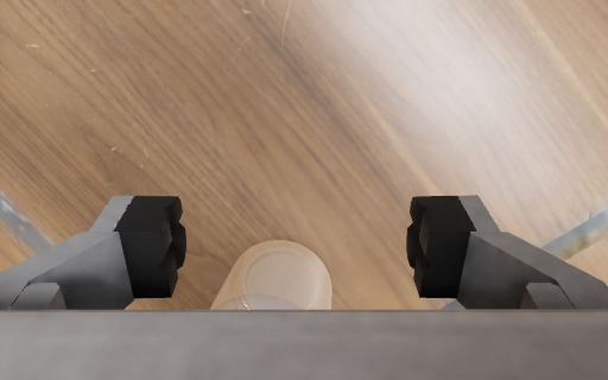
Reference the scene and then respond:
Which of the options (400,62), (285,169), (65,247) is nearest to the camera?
(65,247)

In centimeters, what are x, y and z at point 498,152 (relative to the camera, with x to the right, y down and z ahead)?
(12.5, -2.4, 31.2)

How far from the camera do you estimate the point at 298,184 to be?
12.93 inches

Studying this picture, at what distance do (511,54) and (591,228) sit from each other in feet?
0.42

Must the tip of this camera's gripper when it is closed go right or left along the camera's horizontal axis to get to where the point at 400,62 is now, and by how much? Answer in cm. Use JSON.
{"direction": "right", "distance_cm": 6.2}

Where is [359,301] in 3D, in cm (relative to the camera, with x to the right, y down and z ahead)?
(3.9, 7.9, 34.7)

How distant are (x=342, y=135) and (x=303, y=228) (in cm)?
7.0

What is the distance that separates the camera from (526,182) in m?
0.32

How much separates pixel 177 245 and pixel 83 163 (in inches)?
10.20

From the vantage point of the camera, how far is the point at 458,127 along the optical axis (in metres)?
0.31

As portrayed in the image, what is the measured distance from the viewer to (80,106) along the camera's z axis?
32.7cm

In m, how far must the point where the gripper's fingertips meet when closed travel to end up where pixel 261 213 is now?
0.22

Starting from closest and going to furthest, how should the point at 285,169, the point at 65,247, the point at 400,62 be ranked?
the point at 65,247 < the point at 400,62 < the point at 285,169

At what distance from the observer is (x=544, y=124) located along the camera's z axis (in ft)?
1.00

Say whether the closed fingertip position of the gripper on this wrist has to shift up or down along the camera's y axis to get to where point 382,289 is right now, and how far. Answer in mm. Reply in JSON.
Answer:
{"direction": "down", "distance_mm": 63}

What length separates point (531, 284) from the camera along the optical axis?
8.1cm

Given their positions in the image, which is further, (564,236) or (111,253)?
(564,236)

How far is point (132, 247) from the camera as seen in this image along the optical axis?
0.325ft

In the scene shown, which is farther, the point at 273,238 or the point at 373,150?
the point at 273,238

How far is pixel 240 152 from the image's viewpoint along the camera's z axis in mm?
326

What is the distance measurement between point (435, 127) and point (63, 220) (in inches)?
10.55

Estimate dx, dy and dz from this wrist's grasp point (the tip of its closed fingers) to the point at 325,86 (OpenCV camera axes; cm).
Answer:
(1.6, -7.3, 19.2)

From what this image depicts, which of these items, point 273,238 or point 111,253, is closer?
point 111,253

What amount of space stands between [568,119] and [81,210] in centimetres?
33.3

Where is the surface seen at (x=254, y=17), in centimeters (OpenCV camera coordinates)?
(-3.1, -10.8, 30.3)

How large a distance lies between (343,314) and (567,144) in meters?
0.29

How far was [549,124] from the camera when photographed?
0.30 meters
